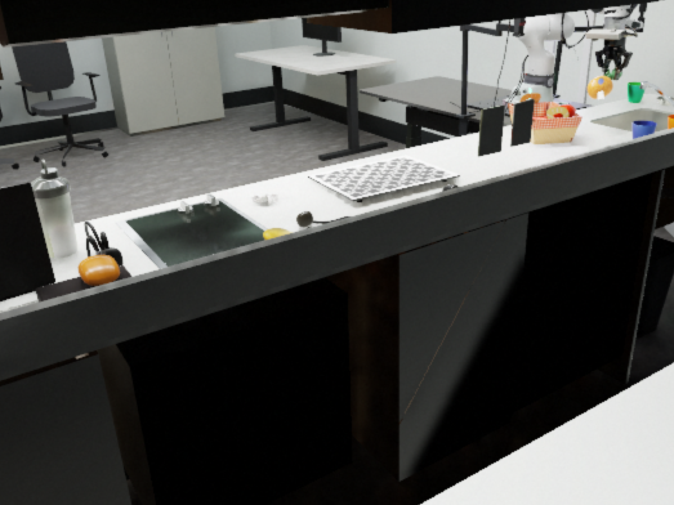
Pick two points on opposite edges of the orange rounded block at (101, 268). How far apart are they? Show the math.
Physical size ≈ 7.9 cm
Edge pixels: (80, 276), (117, 263)
Apparent size = √((117 − 80)² + (276 − 263)²) = 39 px
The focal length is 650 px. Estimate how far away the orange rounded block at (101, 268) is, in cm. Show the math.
Depth = focal length × physical size ÷ apparent size = 650 × 7.9 ÷ 39 = 131.7 cm
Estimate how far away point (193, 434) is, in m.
1.58
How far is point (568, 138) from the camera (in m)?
2.34
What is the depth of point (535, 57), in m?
2.90
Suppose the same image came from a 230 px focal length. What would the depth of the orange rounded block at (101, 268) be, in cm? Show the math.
Depth = focal length × physical size ÷ apparent size = 230 × 7.9 ÷ 39 = 46.6 cm
